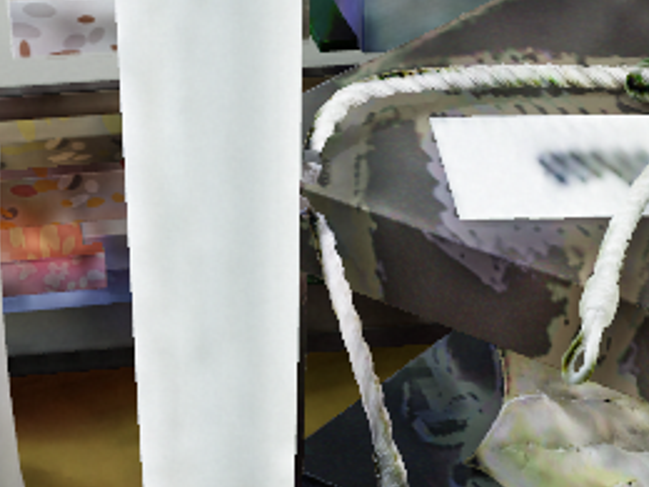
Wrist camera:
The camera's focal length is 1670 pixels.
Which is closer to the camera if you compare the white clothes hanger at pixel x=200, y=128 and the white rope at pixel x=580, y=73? the white clothes hanger
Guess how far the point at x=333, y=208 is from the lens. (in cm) approximately 87.0 cm
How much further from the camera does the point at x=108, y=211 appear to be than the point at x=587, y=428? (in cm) approximately 47.9 cm
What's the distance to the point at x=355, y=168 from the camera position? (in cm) approximately 90.0 cm
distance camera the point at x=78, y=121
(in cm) approximately 155.3 cm
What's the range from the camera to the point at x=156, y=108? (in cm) approximately 5.4 cm
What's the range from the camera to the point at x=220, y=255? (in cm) approximately 5.6 cm
